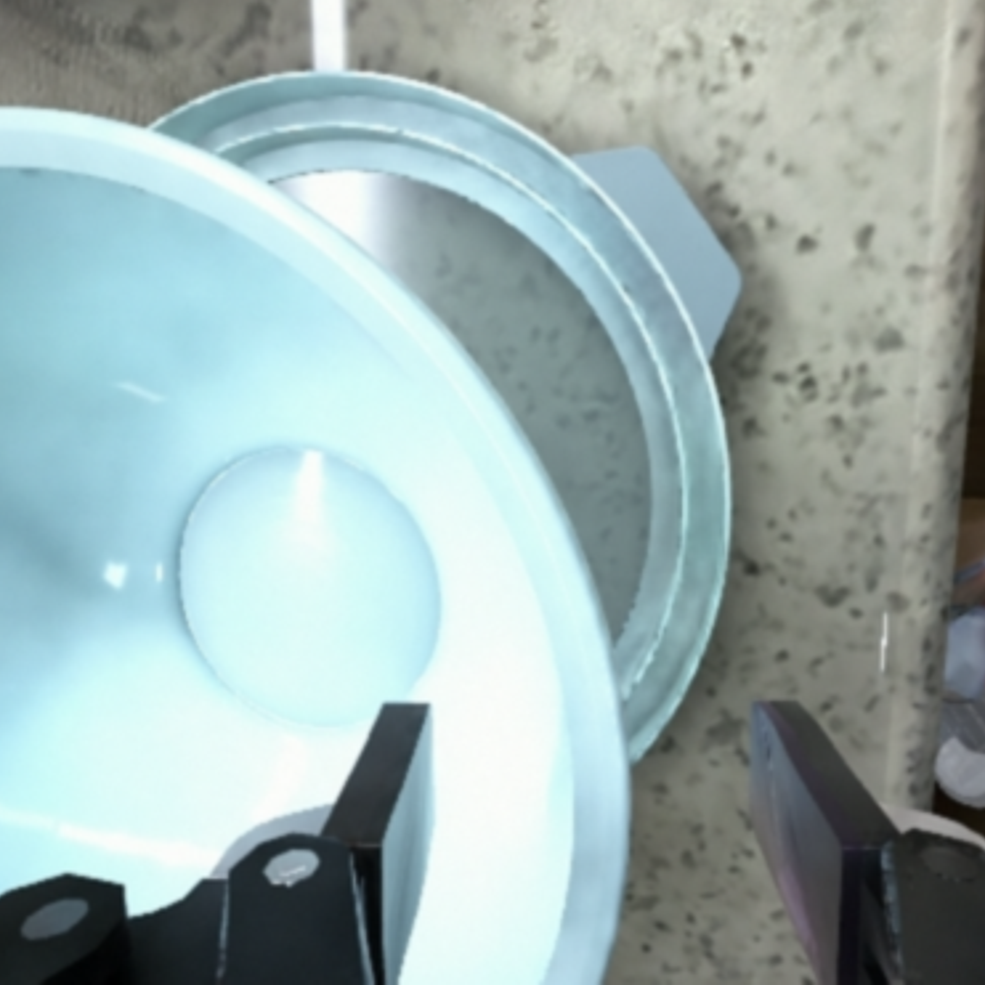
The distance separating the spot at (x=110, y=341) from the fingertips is 13.2 centimetres.
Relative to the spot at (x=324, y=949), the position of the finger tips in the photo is higher.
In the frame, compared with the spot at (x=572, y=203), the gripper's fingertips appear lower.
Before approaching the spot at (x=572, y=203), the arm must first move 0.2 centimetres to the left and 9.7 centimetres up.
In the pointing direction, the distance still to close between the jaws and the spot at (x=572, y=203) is 5.6 centimetres.
